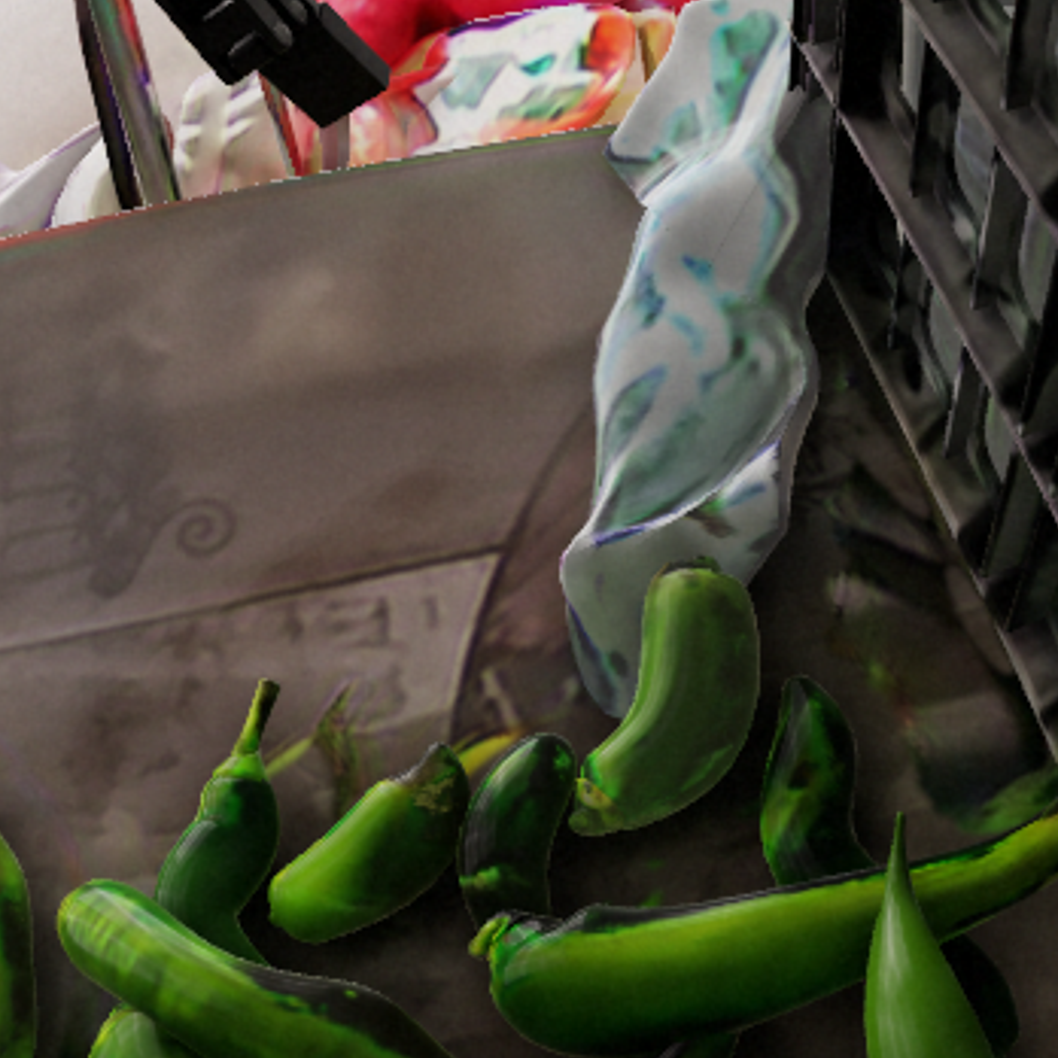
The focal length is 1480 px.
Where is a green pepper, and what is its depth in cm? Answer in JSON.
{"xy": [658, 767], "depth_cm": 29.6}
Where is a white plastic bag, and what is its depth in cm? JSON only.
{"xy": [694, 393], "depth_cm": 35.8}
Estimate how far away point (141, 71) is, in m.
1.01
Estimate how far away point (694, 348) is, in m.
0.36
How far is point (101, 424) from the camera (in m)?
0.37
